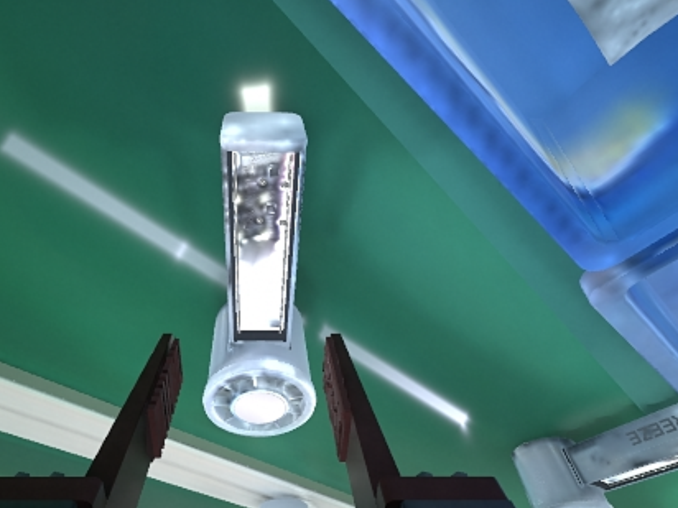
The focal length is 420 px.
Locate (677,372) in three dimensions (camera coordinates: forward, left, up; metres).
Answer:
(0.194, -0.132, -0.049)

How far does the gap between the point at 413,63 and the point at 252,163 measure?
0.068 metres

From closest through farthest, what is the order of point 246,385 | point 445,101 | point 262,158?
point 445,101 → point 262,158 → point 246,385

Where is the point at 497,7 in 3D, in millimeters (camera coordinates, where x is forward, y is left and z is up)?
(151, -47, 78)

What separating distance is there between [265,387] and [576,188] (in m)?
0.143

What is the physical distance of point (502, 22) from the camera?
0.505 ft

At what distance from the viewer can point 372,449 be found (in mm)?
111

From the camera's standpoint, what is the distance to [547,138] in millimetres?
172

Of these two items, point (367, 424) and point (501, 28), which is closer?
point (367, 424)

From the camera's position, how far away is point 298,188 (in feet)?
0.502

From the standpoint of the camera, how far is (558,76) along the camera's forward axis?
0.169m

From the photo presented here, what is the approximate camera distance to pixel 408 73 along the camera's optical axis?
0.101 meters

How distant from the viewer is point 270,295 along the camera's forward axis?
0.603 feet

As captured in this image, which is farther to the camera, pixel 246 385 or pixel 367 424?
pixel 246 385

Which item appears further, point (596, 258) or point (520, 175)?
point (596, 258)

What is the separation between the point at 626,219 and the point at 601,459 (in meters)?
0.282

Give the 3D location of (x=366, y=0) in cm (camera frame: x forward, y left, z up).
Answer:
(9.0, -0.4, 5.1)

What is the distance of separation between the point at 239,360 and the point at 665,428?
313 mm

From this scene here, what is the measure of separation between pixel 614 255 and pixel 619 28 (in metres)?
0.069

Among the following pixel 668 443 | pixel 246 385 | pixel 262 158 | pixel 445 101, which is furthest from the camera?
pixel 668 443

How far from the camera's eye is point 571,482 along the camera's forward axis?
35.0cm

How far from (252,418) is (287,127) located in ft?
0.448

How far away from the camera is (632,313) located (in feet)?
0.542
